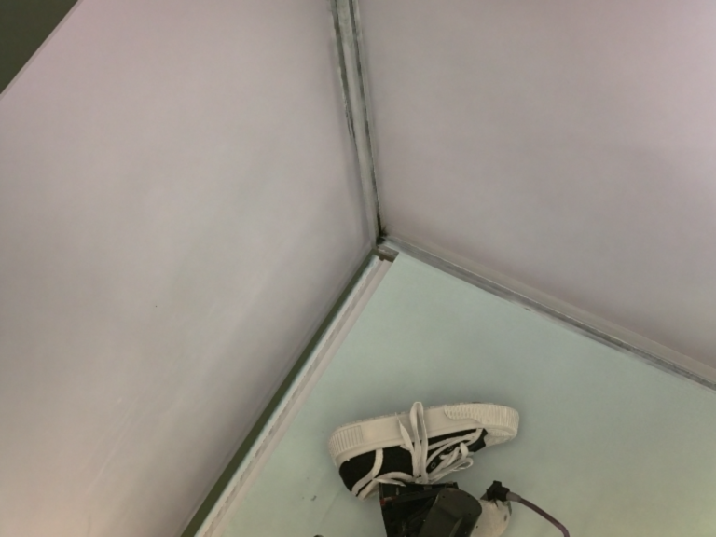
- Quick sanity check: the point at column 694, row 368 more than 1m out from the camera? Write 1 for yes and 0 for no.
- 1
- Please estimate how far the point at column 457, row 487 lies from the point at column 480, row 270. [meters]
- Around 0.40m.
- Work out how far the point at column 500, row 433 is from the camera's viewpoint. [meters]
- Around 2.20m.
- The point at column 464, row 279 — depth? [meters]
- Around 2.40m.
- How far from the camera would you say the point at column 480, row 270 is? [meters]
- Around 2.40m.
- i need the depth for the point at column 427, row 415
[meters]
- Around 2.17m.
